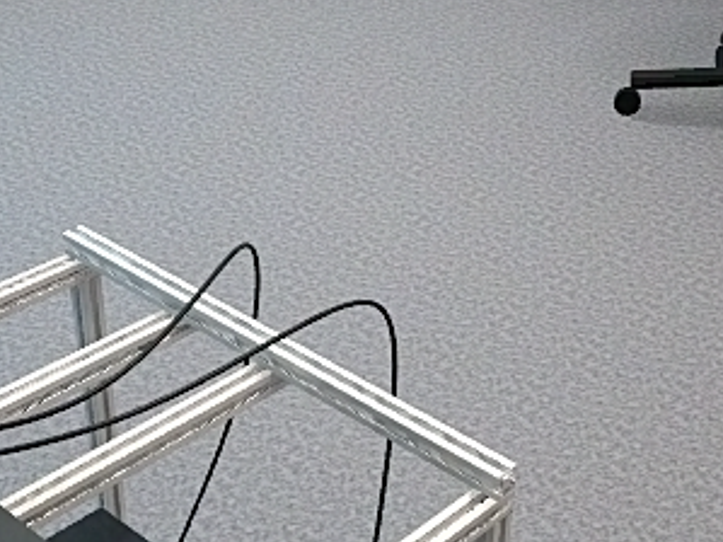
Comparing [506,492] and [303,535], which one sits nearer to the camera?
[506,492]

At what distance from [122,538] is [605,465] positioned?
33.77 inches

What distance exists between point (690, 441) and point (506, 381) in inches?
11.31

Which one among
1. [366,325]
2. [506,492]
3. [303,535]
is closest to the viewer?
[506,492]

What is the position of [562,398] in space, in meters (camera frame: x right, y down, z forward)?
(0.297, 0.188, 1.996)

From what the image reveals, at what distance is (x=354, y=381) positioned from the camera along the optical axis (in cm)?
94.8

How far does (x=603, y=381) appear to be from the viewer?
2.035 meters

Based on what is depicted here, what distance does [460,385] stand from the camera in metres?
2.019

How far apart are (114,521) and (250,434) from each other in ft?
2.269

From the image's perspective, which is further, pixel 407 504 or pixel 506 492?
pixel 407 504

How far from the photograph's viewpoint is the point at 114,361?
3.363 ft

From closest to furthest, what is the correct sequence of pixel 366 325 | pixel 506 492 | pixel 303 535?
pixel 506 492
pixel 303 535
pixel 366 325

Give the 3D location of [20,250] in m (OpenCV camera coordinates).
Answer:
(-0.589, -0.035, 2.353)

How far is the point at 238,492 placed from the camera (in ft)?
5.903

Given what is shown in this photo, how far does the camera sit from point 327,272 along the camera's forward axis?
2303mm

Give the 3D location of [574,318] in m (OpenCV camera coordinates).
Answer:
(0.344, 0.076, 2.188)

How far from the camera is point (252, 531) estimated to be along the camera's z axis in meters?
1.733

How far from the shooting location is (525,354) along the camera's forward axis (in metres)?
2.095

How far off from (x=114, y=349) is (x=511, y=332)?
1.210 metres

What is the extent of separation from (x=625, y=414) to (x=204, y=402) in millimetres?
1117

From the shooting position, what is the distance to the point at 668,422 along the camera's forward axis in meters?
1.947

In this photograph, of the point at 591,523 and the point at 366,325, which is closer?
the point at 591,523

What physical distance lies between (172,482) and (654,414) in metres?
0.700
